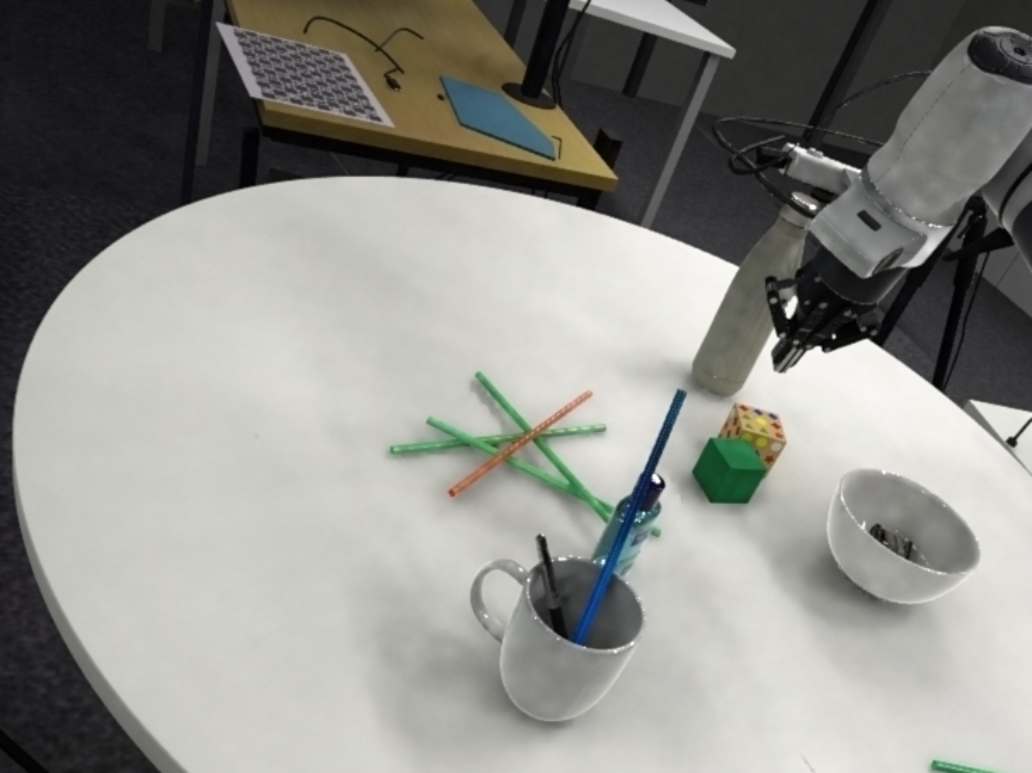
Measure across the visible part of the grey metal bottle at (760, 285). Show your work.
Real size: about 22.2 cm
Opposite edges: (710, 392), (791, 223)
Size in the image = sqrt((791 - 710)^2 + (392 - 223)^2) = 187 px
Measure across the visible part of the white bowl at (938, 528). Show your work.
Real size: about 14.1 cm
Opposite edges: (834, 495), (955, 586)
Size in the image = sqrt((955 - 834)^2 + (586 - 495)^2) = 151 px
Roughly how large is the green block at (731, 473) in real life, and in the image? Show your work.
Real size: about 6.7 cm
Opposite edges: (700, 454), (756, 488)
Size in the image = sqrt((756 - 700)^2 + (488 - 454)^2) = 66 px
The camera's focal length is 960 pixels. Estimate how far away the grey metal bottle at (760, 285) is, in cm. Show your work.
Depth = focal length * real size / size in the image = 960 * 22.2 / 187 = 114.0 cm
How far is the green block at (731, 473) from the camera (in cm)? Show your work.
Depth = focal length * real size / size in the image = 960 * 6.7 / 66 = 97.5 cm
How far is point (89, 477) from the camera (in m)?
0.732
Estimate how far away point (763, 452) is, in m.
1.047
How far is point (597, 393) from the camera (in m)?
1.087
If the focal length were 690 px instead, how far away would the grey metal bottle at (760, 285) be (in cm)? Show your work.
Depth = focal length * real size / size in the image = 690 * 22.2 / 187 = 81.9 cm
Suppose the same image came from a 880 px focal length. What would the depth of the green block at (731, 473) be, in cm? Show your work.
Depth = focal length * real size / size in the image = 880 * 6.7 / 66 = 89.3 cm
